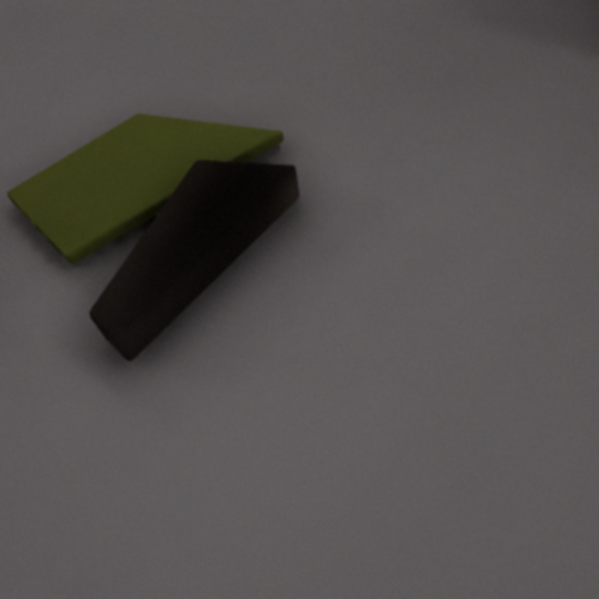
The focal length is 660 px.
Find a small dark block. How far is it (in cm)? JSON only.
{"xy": [165, 273], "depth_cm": 10.5}
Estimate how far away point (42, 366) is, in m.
0.110
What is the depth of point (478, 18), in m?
0.138
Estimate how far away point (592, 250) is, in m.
0.103
